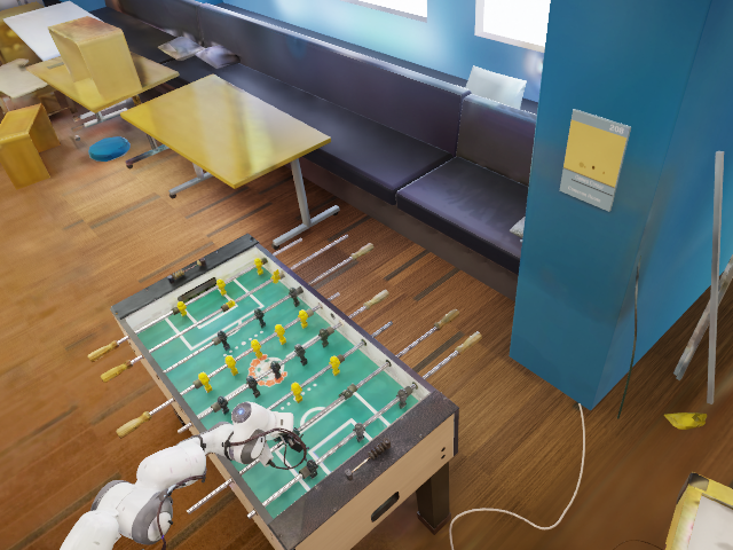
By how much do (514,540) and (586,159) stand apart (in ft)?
5.348

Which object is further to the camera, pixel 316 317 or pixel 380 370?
pixel 316 317

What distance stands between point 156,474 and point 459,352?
118.9 cm

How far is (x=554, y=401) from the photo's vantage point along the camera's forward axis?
2937 mm

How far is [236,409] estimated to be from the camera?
5.659 feet

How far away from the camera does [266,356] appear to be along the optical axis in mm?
2363

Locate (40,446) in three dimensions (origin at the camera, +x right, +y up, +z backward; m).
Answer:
(-1.760, -0.925, -3.029)

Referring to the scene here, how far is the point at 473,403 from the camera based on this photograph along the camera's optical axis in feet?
9.756

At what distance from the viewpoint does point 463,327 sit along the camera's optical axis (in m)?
3.384

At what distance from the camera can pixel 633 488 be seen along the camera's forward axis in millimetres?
2557

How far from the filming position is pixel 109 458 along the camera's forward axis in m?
2.931

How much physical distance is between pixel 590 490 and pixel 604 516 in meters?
0.121

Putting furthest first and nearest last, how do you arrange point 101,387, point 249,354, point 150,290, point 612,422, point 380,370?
point 101,387 → point 612,422 → point 150,290 → point 249,354 → point 380,370

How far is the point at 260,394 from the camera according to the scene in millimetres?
2202

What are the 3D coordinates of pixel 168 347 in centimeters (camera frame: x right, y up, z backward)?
(-86.5, -31.8, -245.6)

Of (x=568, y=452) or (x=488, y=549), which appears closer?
(x=488, y=549)

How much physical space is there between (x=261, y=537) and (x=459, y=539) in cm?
89.1
